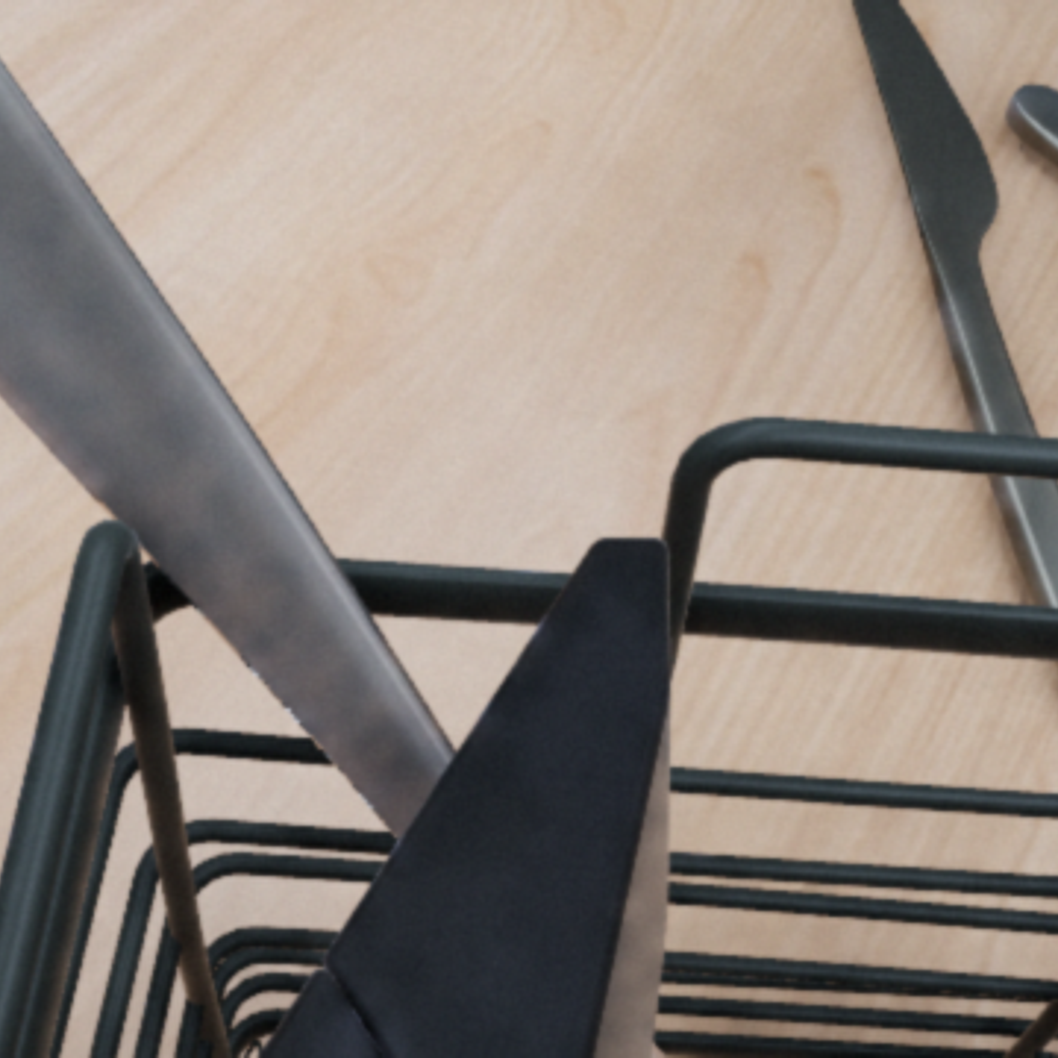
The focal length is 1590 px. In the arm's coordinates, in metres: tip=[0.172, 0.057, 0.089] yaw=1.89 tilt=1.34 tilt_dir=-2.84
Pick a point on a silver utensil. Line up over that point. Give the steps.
Silver utensil: pixel (944, 210)
Where the gripper would land: below the picture
Gap right in the picture ~ 0.066 m
Gap up in the picture ~ 0.210 m
Picture right, in the arm's axes = (cos(yaw), sin(yaw)) = (cos(1.89), sin(1.89)) = (-0.314, 0.949)
Picture up, in the arm's axes = (-sin(yaw), cos(yaw)) = (-0.949, -0.314)
Move = gap right * picture right + gap up * picture up = 0.066 * (-0.314, 0.949) + 0.210 * (-0.949, -0.314) = (-0.220, -0.003) m
New position = tip + move = (0.172, 0.057) + (-0.220, -0.003) = (-0.048, 0.054) m
Distance to move = sqrt((-0.220)**2 + (-0.003)**2) = 0.220 m
Lined up before the move (within 0.02 m)? 0.220 >= 0.02, so no
